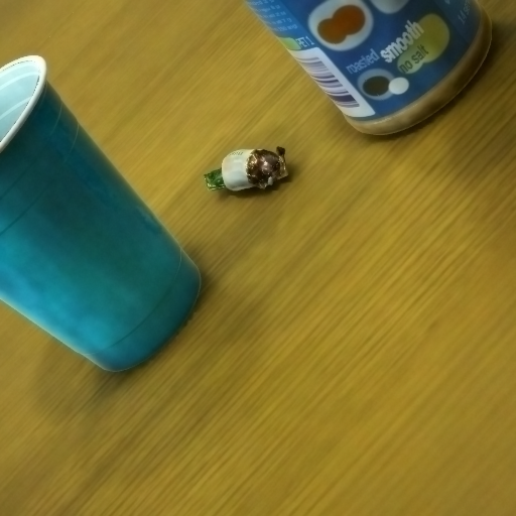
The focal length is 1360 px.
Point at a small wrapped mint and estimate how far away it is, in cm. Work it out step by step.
Pixel: (268, 165)
Opposite edges: (243, 149), (247, 188)
Size in pixels = √((247 - 243)² + (188 - 149)²) = 39 px
True size ≈ 1.8 cm
Depth = focal length · true size / size in pixels = 1360 · 1.8 / 39 = 62.8 cm
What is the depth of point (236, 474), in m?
0.487
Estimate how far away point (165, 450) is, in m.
0.529
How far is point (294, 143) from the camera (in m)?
0.631
